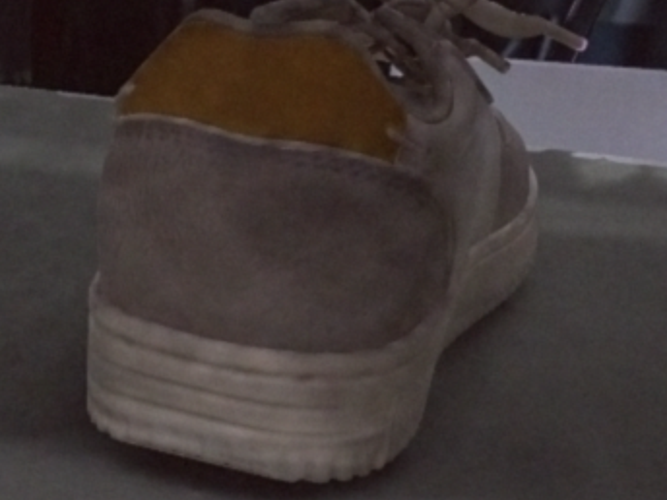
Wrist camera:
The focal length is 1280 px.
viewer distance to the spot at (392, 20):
23.3 cm.
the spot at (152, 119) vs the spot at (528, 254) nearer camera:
The spot at (152, 119).
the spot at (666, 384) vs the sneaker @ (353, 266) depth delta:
6.2 cm.
